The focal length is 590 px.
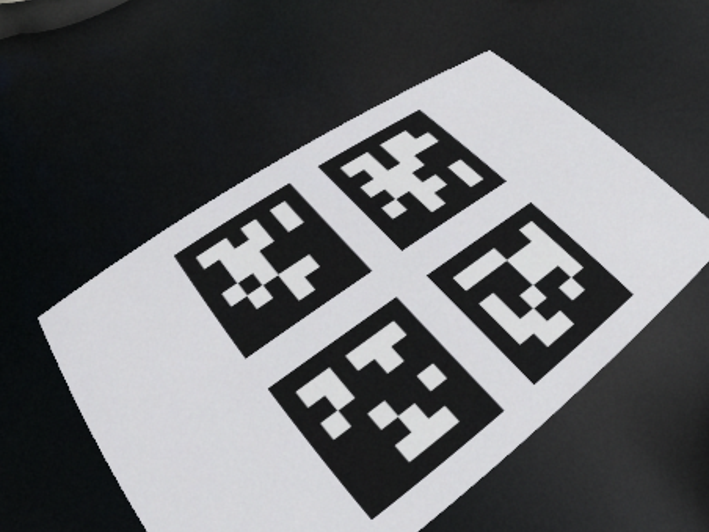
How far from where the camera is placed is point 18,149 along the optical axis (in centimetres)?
23.5

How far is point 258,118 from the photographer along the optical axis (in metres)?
0.230

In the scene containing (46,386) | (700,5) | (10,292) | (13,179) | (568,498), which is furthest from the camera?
(700,5)

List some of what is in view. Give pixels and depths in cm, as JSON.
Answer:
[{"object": "white sheet", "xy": [259, 346], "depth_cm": 17.5}]

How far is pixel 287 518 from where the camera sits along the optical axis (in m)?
0.147

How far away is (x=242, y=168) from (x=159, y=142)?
4.2 cm

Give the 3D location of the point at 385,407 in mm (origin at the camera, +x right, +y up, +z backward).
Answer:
(8, -39, -162)

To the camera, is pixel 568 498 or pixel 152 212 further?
pixel 152 212

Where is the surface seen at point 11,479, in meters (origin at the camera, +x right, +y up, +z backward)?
(-0.109, -0.063, -0.156)

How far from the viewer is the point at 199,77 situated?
0.248 m

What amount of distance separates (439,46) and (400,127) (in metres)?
0.057

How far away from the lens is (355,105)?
230mm

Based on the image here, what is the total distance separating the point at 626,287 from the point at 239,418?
127 mm

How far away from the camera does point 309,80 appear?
24.1 centimetres

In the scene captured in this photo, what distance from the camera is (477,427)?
15.7 centimetres

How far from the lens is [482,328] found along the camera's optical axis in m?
0.173

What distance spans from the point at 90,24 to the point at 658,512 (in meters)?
0.338

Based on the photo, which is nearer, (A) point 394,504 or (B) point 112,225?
(A) point 394,504
